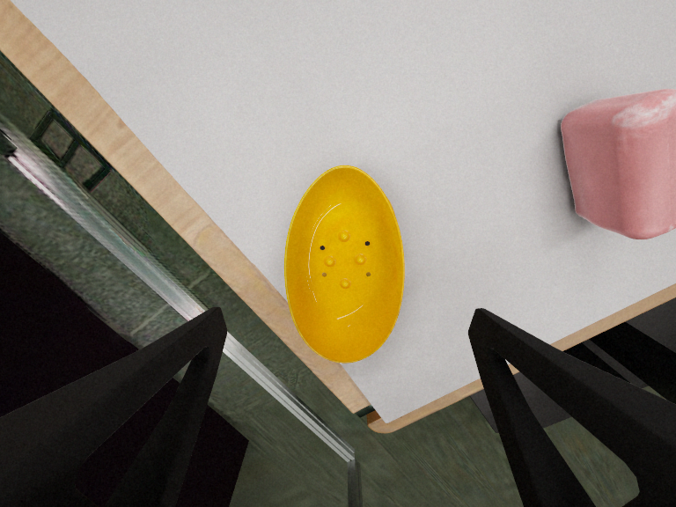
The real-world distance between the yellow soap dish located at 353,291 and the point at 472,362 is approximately 14.6 cm.
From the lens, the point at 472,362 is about 25.9 cm away.
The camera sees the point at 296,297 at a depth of 18.7 cm.
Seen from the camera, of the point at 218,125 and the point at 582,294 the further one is the point at 582,294.
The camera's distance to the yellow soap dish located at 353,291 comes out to 20.7 cm.
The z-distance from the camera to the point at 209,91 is 18.0 cm.
